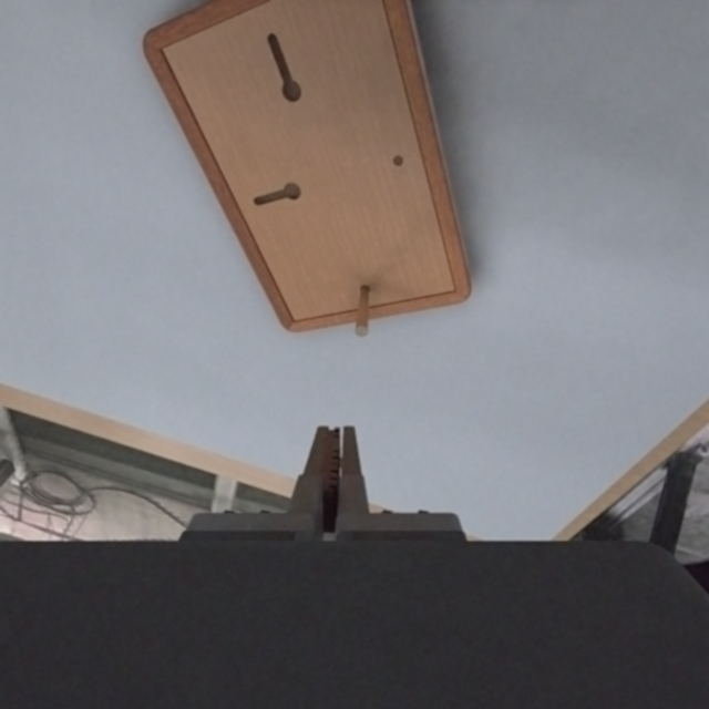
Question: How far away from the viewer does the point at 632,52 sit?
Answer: about 21.3cm

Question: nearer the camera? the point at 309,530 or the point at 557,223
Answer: the point at 309,530

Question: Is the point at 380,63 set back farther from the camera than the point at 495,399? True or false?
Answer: false

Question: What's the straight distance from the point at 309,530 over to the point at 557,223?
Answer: about 22.7cm

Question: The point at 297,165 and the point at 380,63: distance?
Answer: about 6.1cm

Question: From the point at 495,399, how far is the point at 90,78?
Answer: about 31.1cm

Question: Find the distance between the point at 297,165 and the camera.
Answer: about 24.9cm

